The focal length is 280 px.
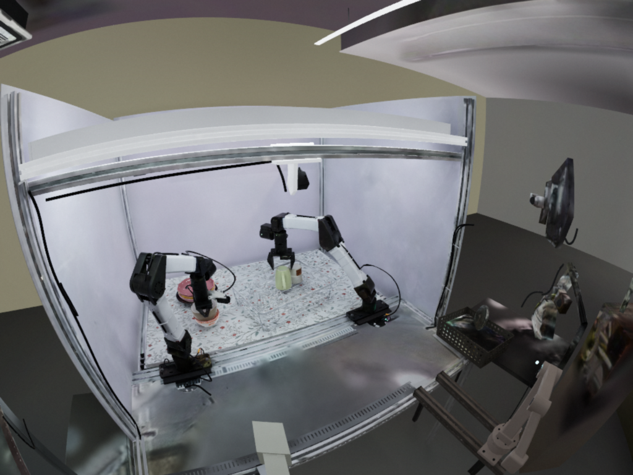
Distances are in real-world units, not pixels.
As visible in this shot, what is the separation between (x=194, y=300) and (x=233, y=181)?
788mm

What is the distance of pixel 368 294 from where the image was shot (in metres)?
1.129

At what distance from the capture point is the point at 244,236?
65.21 inches

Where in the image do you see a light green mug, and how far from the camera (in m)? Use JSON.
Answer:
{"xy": [283, 279], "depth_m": 1.299}

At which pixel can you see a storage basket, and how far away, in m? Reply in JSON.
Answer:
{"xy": [472, 341], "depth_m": 0.825}

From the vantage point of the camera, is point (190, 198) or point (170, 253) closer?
point (170, 253)

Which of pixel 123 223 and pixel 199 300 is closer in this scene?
pixel 199 300

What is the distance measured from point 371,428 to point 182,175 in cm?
144.3

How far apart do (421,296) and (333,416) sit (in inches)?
27.37

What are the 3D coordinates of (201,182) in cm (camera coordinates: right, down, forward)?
(-63.7, -30.4, 142.7)

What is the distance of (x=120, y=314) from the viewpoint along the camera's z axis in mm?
871

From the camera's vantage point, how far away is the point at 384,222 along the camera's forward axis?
52.68 inches

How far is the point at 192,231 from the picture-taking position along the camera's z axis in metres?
1.486

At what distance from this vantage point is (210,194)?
1473 millimetres

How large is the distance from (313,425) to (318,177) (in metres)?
1.440

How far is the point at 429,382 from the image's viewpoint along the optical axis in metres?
0.785

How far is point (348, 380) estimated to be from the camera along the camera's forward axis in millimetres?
834

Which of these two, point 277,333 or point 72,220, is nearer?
point 72,220

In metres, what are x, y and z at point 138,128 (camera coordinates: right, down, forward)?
(-0.325, -0.200, 0.406)
